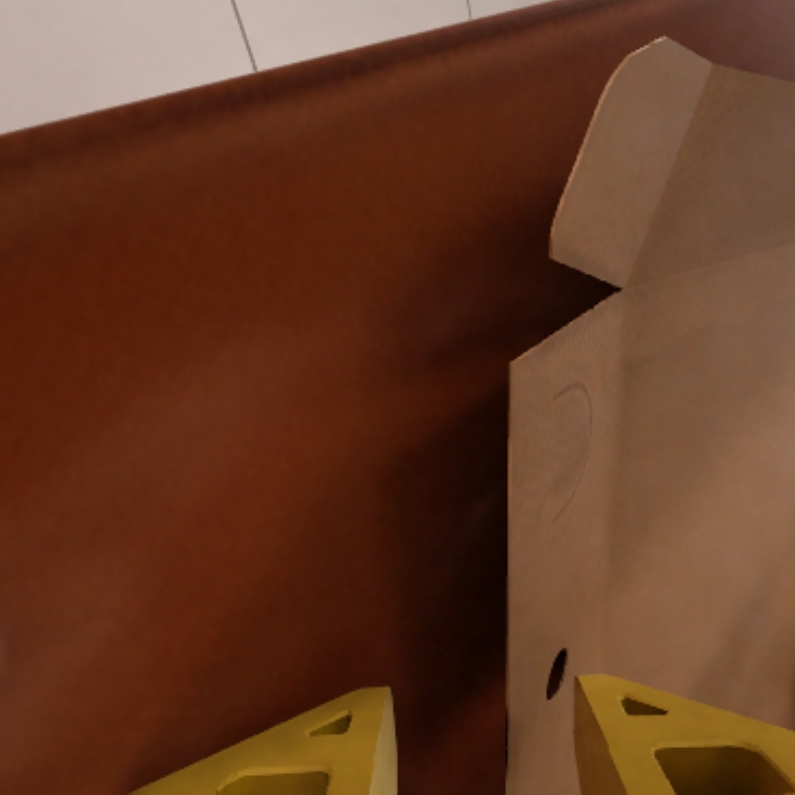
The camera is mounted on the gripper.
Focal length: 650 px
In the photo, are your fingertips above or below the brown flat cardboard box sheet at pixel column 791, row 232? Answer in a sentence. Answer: The fingertips appear below the brown flat cardboard box sheet at pixel column 791, row 232 in the photo.
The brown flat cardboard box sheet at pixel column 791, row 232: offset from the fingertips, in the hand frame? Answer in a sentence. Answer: For the tool tip to get to the brown flat cardboard box sheet, move it 0.077 m right, 0.055 m up and 0.083 m forward.
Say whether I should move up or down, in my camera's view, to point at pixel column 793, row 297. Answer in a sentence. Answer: For the jaws to point directly at pixel column 793, row 297, the camera frame direction is up.
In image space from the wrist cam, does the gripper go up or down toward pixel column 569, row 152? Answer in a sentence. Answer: The gripper, to aim squarely at pixel column 569, row 152, must move in the image up.
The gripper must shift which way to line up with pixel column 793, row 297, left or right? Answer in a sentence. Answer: Relative to the gripper, pixel column 793, row 297 is on the right.
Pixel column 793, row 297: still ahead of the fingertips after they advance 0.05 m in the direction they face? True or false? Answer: True.
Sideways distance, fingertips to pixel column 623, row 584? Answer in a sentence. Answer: The lateral shift required before the jaws line up with pixel column 623, row 584 is 0.030 m right.
